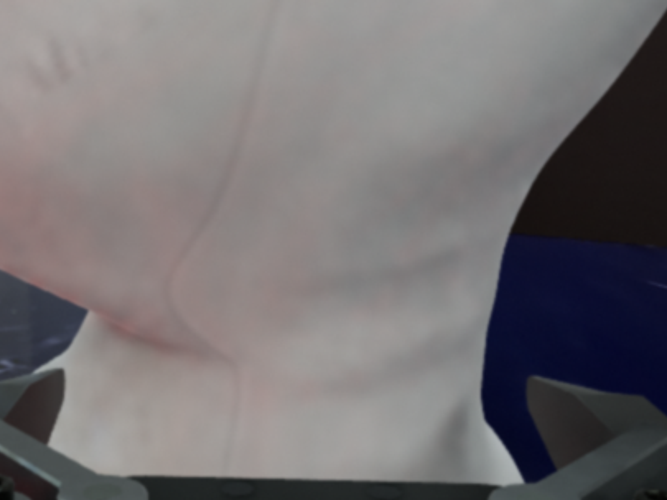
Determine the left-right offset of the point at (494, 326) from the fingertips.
Right 8.6 cm.
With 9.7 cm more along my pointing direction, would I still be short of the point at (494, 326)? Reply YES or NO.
YES.
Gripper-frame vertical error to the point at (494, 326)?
Down 3.7 cm.
